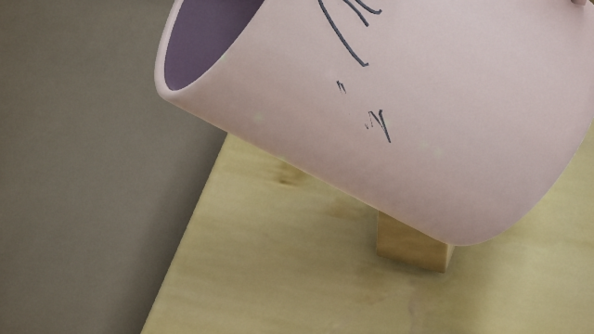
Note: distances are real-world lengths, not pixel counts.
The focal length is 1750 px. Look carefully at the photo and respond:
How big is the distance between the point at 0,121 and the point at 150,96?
5.7cm

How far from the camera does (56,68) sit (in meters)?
0.674

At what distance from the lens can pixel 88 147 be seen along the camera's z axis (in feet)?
2.125

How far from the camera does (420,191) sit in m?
0.436

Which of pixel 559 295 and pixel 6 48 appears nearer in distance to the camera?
pixel 559 295

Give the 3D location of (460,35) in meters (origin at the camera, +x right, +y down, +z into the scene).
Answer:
(0.039, -0.031, 0.418)

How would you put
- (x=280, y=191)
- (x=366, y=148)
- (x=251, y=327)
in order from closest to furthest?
(x=366, y=148) → (x=251, y=327) → (x=280, y=191)

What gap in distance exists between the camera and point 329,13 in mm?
405

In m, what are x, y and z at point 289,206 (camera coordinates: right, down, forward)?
(-0.003, 0.014, 0.612)

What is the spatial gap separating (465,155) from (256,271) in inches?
7.03

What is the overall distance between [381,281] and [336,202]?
3.8 centimetres

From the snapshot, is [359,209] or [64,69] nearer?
[359,209]

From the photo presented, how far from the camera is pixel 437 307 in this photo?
58.3cm

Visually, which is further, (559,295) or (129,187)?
(129,187)

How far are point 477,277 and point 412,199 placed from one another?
6.18 inches

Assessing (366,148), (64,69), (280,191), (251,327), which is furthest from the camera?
(64,69)

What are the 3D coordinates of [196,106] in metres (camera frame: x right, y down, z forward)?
(-0.025, -0.015, 0.427)

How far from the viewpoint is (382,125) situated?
421 millimetres

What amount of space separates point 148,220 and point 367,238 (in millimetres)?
81

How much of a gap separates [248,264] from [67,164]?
9.0cm

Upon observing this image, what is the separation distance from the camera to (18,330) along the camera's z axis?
1.950 ft

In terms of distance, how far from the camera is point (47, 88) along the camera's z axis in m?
0.668

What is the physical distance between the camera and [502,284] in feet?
1.932
